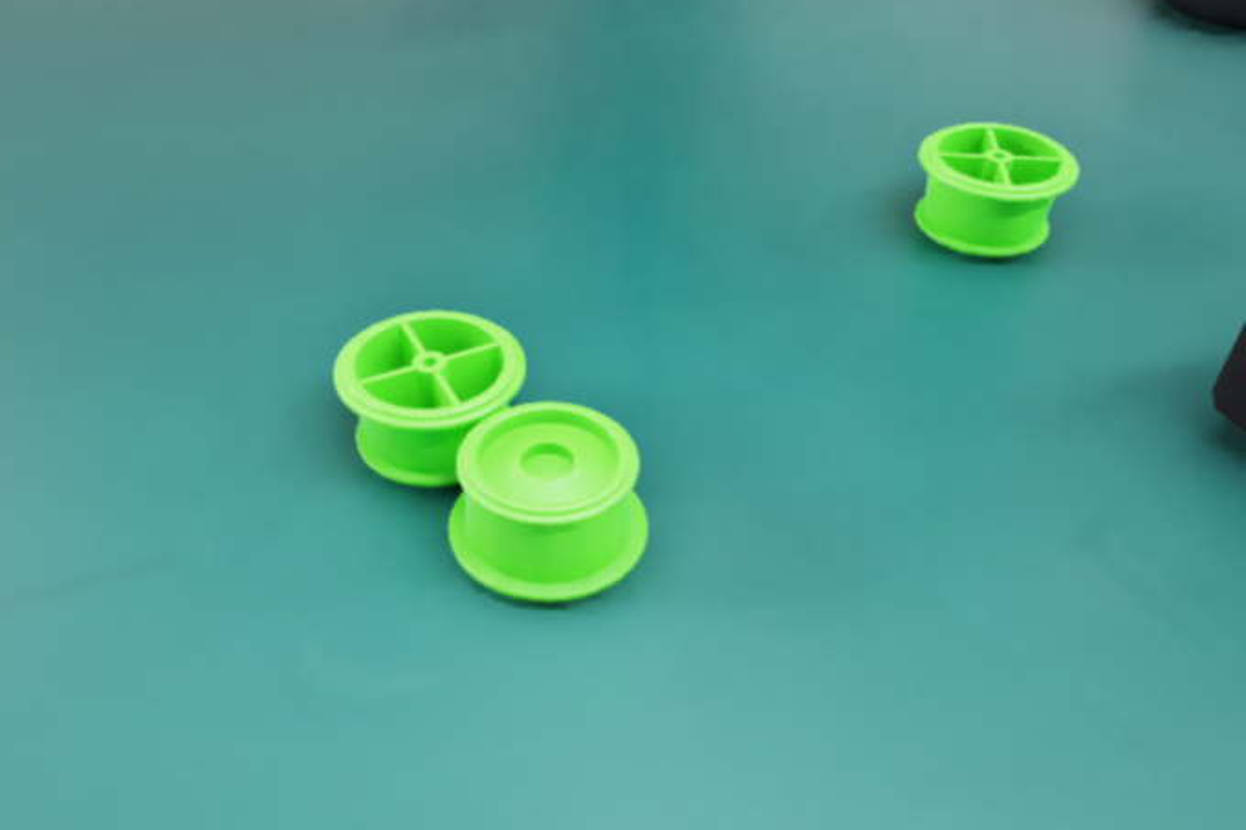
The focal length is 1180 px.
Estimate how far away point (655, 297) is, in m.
0.21
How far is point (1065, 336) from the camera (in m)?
0.20
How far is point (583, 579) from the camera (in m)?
0.16
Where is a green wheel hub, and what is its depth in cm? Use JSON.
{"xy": [528, 543], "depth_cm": 15.6}
